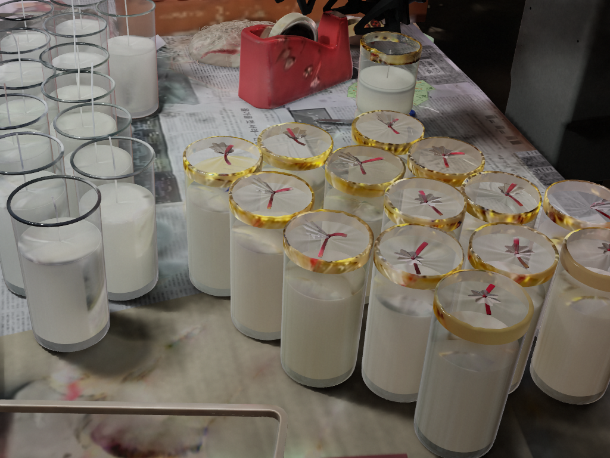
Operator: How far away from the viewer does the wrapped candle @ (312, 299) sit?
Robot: From the viewpoint of this photo, the wrapped candle @ (312, 299) is 0.72 m away.
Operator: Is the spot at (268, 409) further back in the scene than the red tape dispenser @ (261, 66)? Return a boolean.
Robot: False
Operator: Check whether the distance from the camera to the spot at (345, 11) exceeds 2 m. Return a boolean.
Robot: False
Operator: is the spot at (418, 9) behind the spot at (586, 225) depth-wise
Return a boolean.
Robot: True
